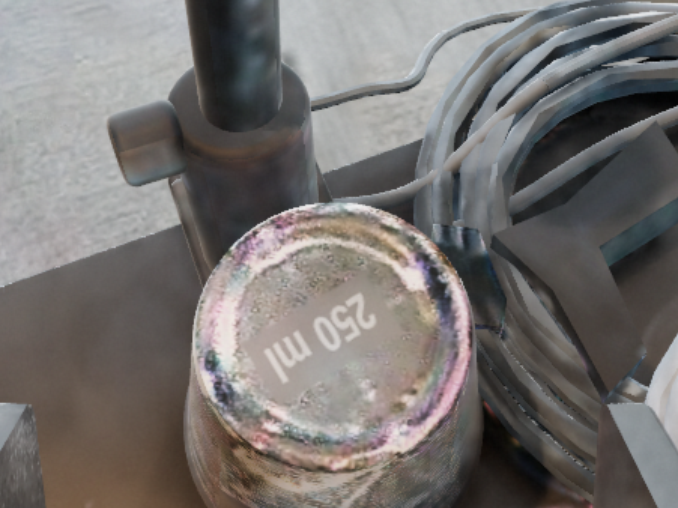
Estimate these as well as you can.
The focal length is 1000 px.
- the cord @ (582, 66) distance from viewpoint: 30 cm
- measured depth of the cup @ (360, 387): 19 cm
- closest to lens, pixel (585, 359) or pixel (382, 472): pixel (382, 472)
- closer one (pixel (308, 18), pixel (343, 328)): pixel (343, 328)
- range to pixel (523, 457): 26 cm
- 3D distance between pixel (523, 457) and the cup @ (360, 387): 9 cm
